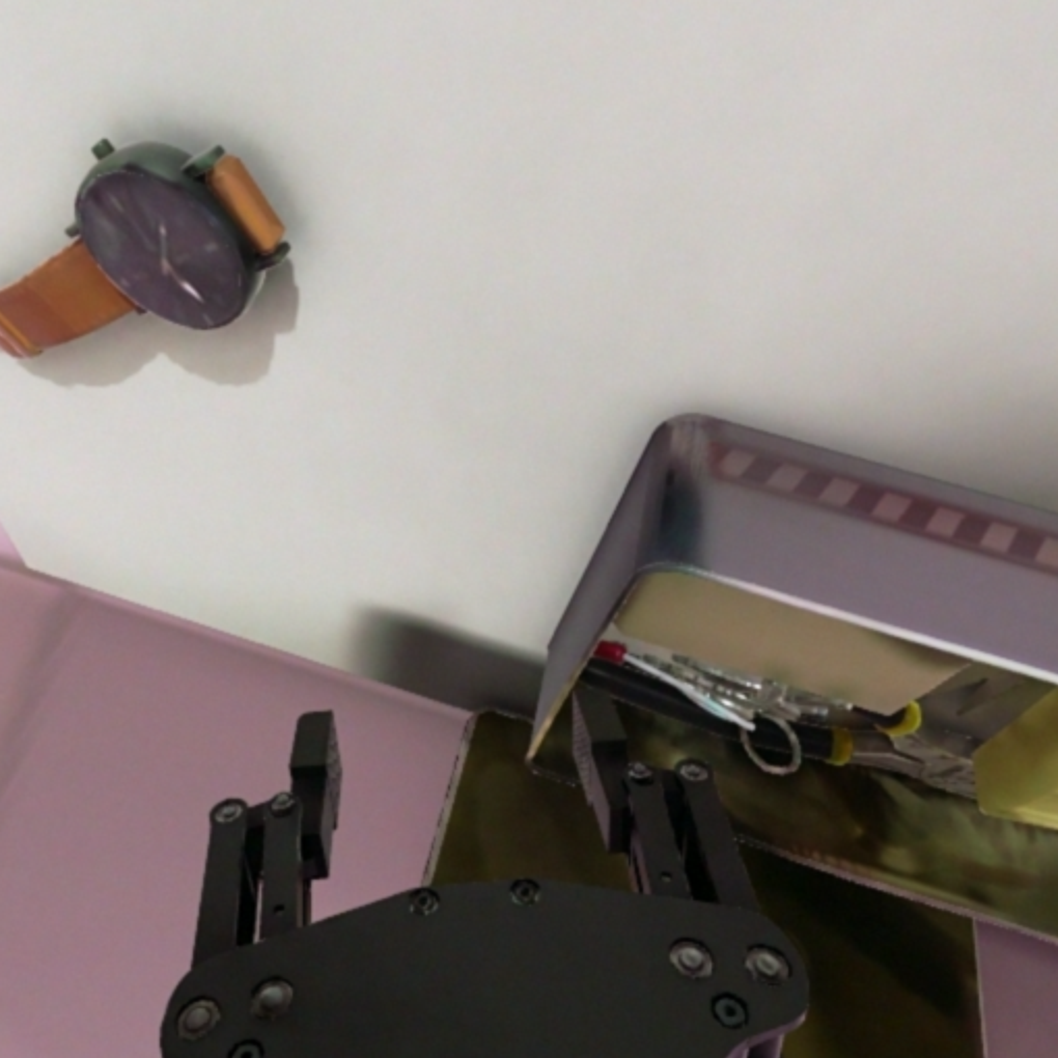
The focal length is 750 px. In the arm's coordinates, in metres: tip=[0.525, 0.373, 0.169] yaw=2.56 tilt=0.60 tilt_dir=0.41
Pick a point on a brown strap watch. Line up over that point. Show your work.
Brown strap watch: pixel (158, 237)
Spot straight below the gripper: (531, 479)
Offset right in the image ≈ -0.084 m
Offset up in the image ≈ 0.075 m
Image right, in the arm's axes = (cos(yaw), sin(yaw)) = (cos(2.56), sin(2.56)) = (-0.836, 0.549)
Image up, in the arm's axes = (-sin(yaw), cos(yaw)) = (-0.549, -0.836)
Move = offset right * image right + offset up * image up = -0.084 * (-0.836, 0.549) + 0.075 * (-0.549, -0.836) = (0.029, -0.109) m
Goal = tip + move = (0.525, 0.373) + (0.029, -0.109) = (0.554, 0.264) m
Length of the move = sqrt(0.029^2 + (-0.109)^2) = 0.113 m
Lined up before the move (within 0.02 m)? 0.113 >= 0.02, so no
